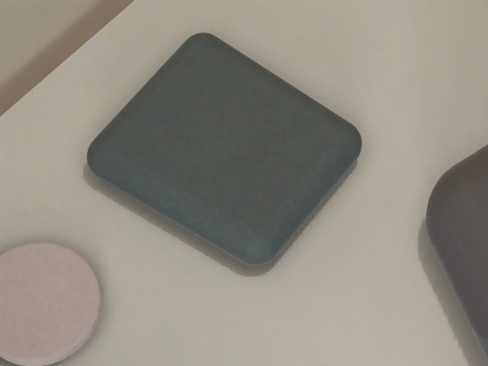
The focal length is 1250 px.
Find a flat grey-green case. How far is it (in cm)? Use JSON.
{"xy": [225, 135], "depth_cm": 66.9}
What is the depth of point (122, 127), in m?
0.672
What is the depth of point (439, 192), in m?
0.635
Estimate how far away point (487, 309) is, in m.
0.605
